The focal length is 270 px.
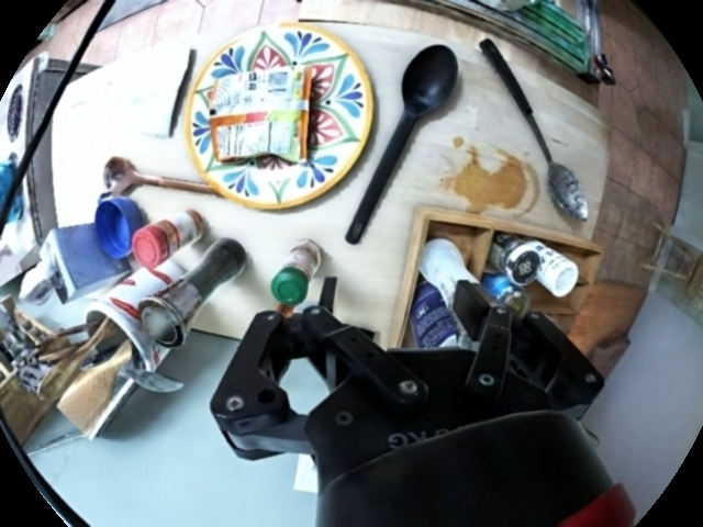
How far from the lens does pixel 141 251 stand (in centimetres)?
26.8

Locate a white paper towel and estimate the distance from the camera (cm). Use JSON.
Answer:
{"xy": [149, 91], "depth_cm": 27.3}

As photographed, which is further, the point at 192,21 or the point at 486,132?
the point at 192,21

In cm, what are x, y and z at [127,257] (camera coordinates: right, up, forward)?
(-44.5, 1.2, 40.0)

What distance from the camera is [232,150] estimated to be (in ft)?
0.98

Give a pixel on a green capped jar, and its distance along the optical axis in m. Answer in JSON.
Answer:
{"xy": [307, 251], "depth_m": 0.341}

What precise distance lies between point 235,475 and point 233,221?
35.5 centimetres

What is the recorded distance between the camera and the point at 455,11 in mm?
271

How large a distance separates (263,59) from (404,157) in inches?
9.46

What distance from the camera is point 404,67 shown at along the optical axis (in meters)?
0.28

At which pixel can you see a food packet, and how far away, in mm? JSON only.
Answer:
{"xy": [237, 109], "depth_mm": 278}

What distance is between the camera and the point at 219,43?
262mm

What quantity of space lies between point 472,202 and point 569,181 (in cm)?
19.0

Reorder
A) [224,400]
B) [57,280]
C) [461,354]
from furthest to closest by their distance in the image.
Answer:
1. [57,280]
2. [461,354]
3. [224,400]

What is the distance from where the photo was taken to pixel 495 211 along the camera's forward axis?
1.170 ft

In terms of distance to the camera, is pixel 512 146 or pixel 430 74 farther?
pixel 512 146

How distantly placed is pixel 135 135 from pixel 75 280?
0.27 m

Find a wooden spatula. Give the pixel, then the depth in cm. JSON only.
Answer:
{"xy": [100, 394], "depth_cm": 21.7}

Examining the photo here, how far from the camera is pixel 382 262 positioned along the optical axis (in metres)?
0.39

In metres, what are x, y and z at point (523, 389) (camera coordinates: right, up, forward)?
(0.059, -0.043, 0.071)

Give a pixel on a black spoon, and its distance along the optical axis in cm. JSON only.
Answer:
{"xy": [421, 75], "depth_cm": 28.0}

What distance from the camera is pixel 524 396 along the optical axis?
6.8cm
